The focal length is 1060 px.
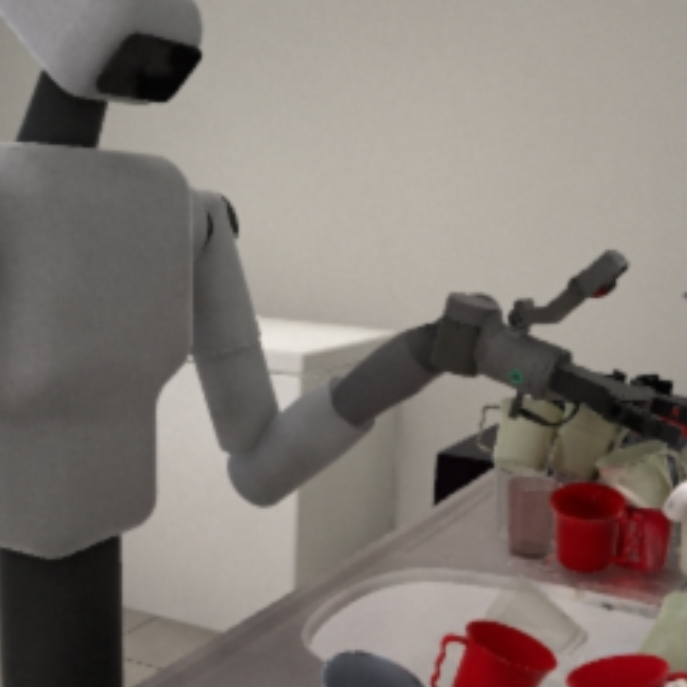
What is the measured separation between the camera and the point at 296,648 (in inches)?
38.78

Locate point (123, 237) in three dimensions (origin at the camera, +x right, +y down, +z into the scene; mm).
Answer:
(-203, -96, 1004)

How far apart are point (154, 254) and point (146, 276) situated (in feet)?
0.082

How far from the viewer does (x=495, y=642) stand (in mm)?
977

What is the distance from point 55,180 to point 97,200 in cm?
5.2

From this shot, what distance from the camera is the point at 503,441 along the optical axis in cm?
134.6

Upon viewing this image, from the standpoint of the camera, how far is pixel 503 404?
1371 mm

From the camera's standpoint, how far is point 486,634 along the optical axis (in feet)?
3.197

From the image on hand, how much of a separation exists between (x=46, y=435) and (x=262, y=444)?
1.092 ft

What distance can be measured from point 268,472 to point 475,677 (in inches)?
16.68

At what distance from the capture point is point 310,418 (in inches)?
47.71

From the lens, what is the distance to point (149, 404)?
3.569 ft

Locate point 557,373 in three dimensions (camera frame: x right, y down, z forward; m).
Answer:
(0.215, 0.031, 1.066)

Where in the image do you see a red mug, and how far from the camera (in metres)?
(577,512), 1.283 metres

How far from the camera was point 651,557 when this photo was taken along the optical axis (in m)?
1.248
